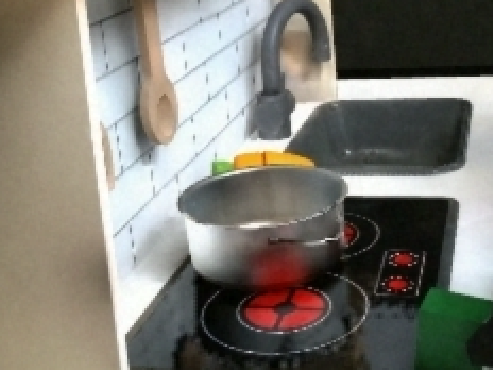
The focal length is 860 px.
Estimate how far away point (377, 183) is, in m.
0.760
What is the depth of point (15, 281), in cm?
47.9
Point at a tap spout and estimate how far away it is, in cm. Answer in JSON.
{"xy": [273, 60], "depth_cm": 89.4}
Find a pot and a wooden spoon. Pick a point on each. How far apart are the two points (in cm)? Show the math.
Pot: pixel (241, 243), depth ≈ 56.1 cm
Wooden spoon: pixel (166, 107), depth ≈ 64.6 cm
Difference across the image ≈ 10.6 cm
Depth difference = 64.6 - 56.1 = 8.5 cm
Straight-line distance = sqrt(difference across the image^2 + depth difference^2) = sqrt(10.6^2 + 8.5^2) = 13.6 cm
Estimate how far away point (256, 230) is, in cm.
55.7
